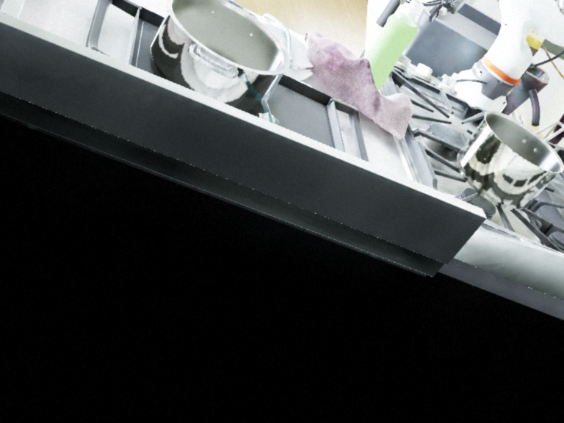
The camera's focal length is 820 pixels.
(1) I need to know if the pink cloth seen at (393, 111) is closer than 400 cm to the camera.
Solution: Yes.
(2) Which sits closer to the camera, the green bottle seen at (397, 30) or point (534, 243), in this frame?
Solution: Point (534, 243).
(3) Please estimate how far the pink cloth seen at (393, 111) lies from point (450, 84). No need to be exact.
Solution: 39 cm.
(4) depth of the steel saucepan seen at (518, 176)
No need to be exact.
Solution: 141 cm.
